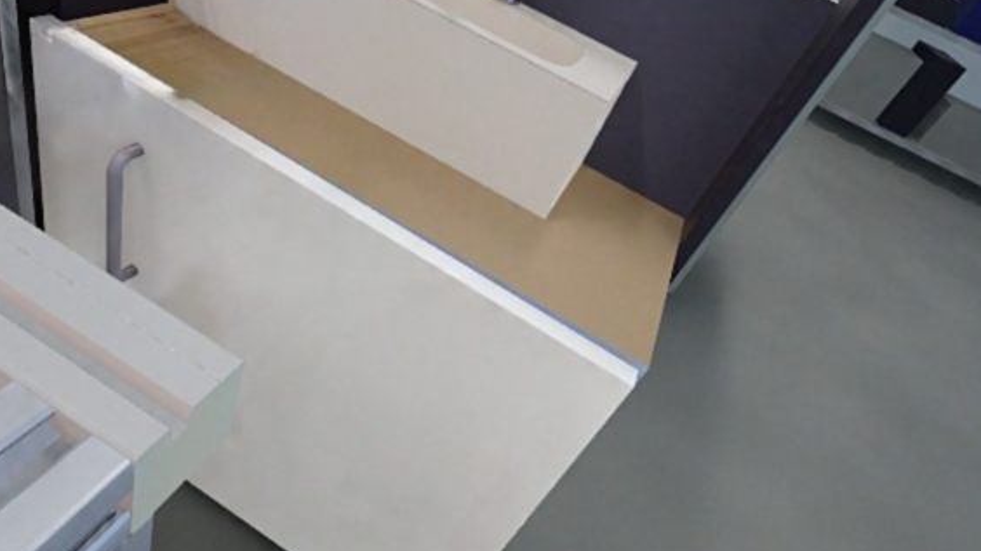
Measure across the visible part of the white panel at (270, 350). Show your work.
Physical size ~ 45.6 cm
Edges: (43, 213), (533, 510)
Apparent size = sqrt((533 - 43)**2 + (510 - 213)**2) = 573 px
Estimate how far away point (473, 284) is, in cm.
36.5
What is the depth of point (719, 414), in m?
1.017
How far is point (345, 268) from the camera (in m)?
0.397
